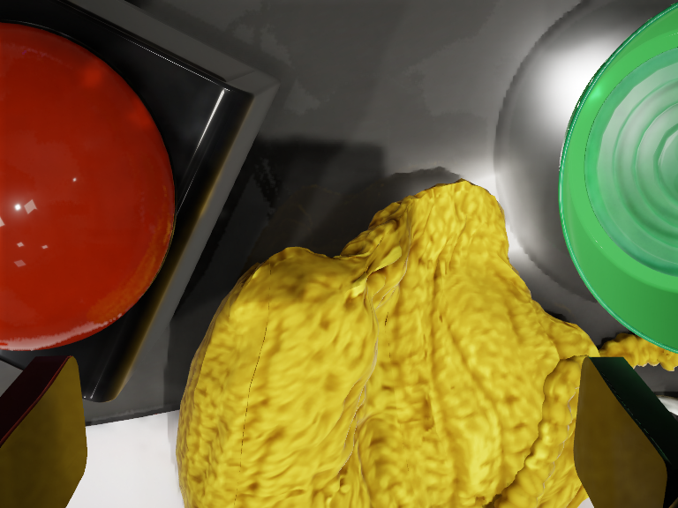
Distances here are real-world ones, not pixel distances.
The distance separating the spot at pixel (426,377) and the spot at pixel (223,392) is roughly 7.4 cm.
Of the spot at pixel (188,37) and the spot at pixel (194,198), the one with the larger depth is the spot at pixel (188,37).
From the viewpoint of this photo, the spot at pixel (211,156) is 22.5 cm away.
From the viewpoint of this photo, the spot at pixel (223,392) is 24.6 cm away.
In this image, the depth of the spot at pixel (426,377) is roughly 28.1 cm.
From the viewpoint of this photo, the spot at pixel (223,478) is 25.5 cm away.
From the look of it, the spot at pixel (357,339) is 24.9 cm from the camera.
